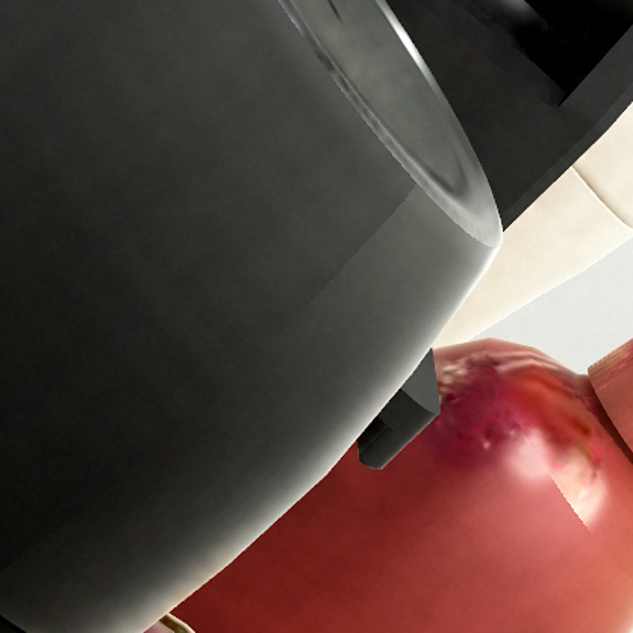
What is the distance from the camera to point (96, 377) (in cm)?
40.9

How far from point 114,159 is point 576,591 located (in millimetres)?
378

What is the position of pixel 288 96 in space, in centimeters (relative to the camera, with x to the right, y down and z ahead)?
(-0.3, -2.5, 40.7)

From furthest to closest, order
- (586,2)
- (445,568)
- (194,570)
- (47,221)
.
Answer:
(445,568) > (586,2) > (194,570) > (47,221)

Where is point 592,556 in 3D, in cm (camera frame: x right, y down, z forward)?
(5.8, 5.0, 76.6)

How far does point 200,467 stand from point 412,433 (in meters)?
0.145

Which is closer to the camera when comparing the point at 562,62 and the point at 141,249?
the point at 141,249

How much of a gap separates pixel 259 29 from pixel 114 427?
0.157ft

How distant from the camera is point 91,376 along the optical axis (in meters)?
0.408

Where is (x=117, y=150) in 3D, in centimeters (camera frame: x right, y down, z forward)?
(-2.2, -1.8, 40.4)

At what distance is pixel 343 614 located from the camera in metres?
0.767

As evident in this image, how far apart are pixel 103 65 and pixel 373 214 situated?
0.036 metres

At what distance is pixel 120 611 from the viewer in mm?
435

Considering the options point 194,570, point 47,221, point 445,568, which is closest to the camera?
point 47,221

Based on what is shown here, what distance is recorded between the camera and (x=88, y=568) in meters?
0.424

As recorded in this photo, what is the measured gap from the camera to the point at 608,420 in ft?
2.557

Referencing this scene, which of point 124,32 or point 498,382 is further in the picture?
point 498,382

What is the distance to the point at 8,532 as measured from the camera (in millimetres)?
415

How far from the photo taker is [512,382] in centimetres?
77.5

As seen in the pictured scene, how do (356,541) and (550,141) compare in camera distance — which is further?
(356,541)

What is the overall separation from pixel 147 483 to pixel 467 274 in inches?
1.85

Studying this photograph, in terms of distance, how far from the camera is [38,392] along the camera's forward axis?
16.06 inches

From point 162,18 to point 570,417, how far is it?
37.9cm
